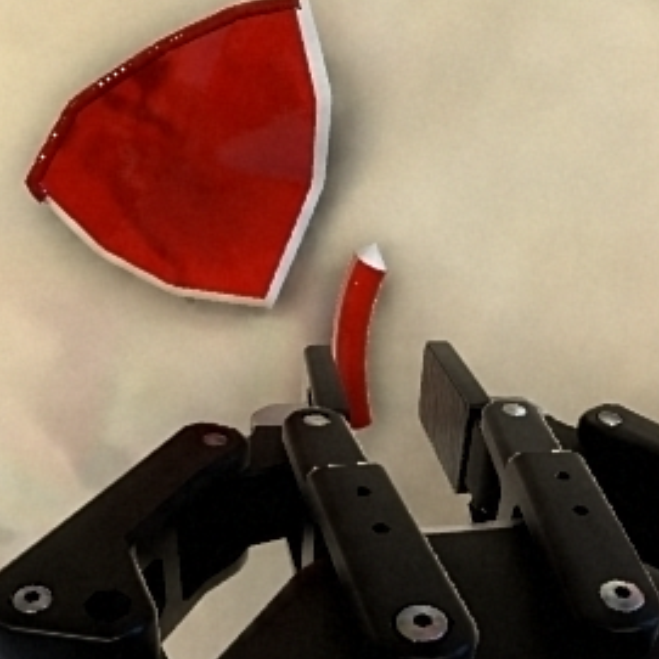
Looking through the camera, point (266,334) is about 0.205 meters away.
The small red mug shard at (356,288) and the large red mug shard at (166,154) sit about 0.063 meters from each other.
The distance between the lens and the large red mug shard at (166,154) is 0.179 meters.
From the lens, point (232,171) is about 0.181 meters away.
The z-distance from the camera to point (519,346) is 0.217 meters.
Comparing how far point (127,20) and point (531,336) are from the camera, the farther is point (531,336).
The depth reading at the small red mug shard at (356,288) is 0.189 meters.
